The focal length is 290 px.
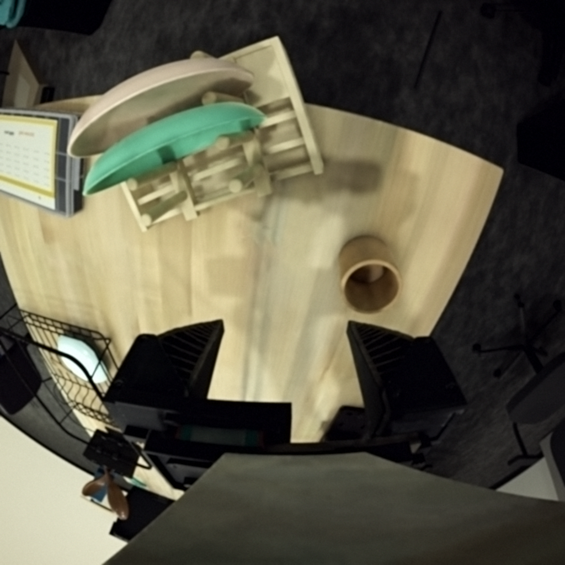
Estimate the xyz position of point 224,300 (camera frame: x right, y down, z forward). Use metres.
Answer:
(-0.071, 0.022, 0.352)

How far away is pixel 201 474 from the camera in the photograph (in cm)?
9.6

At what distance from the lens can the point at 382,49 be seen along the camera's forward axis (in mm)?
762

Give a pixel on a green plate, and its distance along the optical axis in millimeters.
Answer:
(191, 130), 109 millimeters

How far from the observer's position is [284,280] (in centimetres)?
32.6

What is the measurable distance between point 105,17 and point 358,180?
1467mm

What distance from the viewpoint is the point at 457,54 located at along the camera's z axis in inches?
27.82

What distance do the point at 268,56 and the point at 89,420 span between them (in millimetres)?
976

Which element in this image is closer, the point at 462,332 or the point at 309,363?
the point at 309,363

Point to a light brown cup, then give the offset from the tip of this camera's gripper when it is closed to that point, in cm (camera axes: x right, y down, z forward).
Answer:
(364,277), offset (8.6, -3.0, 10.3)

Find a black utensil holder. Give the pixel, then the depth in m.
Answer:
(118, 466), 0.532 m

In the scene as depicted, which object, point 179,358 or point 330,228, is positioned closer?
point 179,358

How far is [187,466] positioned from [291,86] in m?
0.236

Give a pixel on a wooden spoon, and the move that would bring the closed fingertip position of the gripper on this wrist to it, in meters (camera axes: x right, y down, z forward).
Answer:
(98, 483), offset (-0.496, 0.513, 0.335)

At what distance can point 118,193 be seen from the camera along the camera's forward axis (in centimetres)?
29.3

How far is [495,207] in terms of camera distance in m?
0.990

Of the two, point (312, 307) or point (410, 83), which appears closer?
point (312, 307)

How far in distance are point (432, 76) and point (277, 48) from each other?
1.015 m

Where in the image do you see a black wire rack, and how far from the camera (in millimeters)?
[94, 387], 360 millimeters

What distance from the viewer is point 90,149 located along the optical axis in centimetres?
15.2

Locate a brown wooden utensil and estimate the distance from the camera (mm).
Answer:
[120,510], 463 mm

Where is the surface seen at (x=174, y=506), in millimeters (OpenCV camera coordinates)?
(-16, 33, 32)

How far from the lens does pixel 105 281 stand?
366 mm
